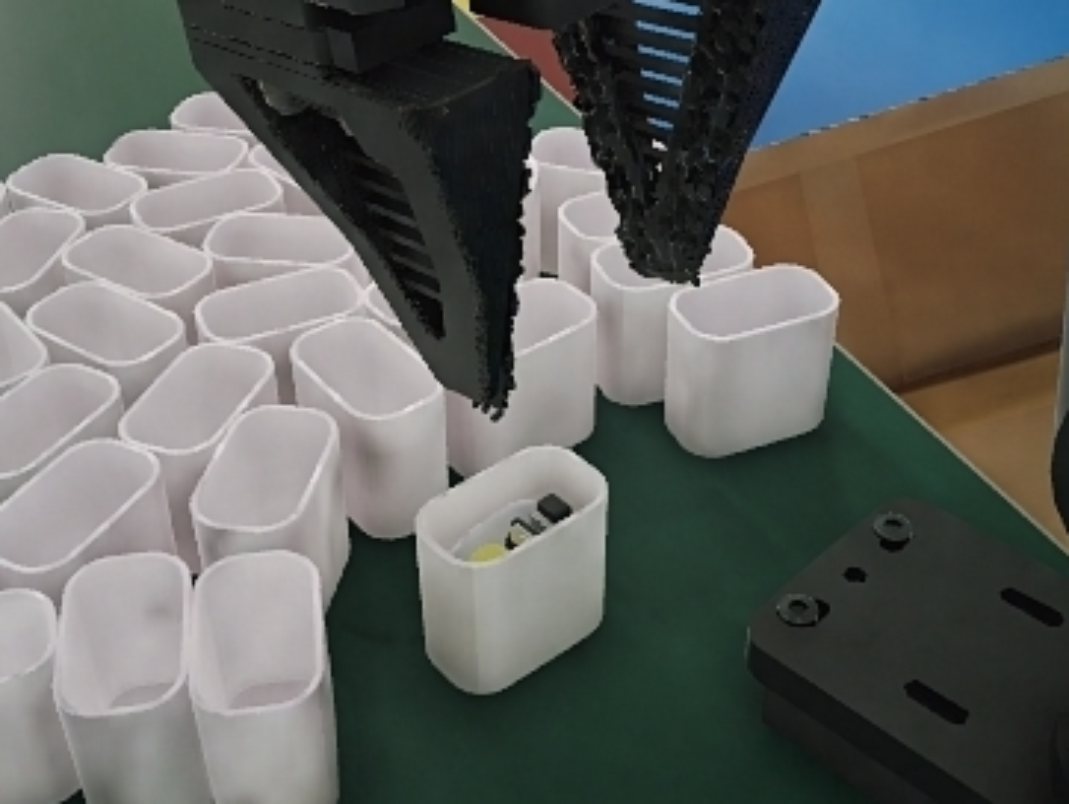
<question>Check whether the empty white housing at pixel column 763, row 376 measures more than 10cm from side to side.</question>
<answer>no</answer>
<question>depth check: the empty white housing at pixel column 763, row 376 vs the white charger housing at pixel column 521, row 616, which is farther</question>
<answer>the empty white housing</answer>
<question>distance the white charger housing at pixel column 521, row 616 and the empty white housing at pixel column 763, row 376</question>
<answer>11cm</answer>
